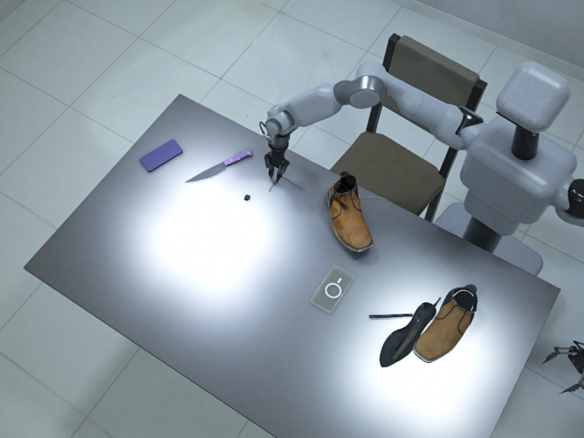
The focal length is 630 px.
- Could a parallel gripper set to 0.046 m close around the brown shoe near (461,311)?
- No.
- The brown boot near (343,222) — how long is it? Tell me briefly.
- around 0.25 m
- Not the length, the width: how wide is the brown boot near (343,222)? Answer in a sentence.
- That'd be about 0.11 m.
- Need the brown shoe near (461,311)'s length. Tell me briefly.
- About 0.28 m, I think.
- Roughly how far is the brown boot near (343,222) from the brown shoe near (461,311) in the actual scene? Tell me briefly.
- Roughly 0.49 m in a straight line.
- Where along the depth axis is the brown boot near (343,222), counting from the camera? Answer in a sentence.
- It's roughly 2.17 m from the lens.
